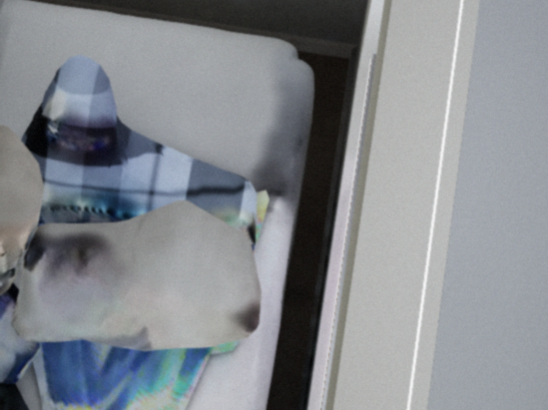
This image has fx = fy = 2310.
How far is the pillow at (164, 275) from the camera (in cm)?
433.6
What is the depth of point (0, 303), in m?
4.42
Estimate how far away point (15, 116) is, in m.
4.67
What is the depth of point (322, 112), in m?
5.42
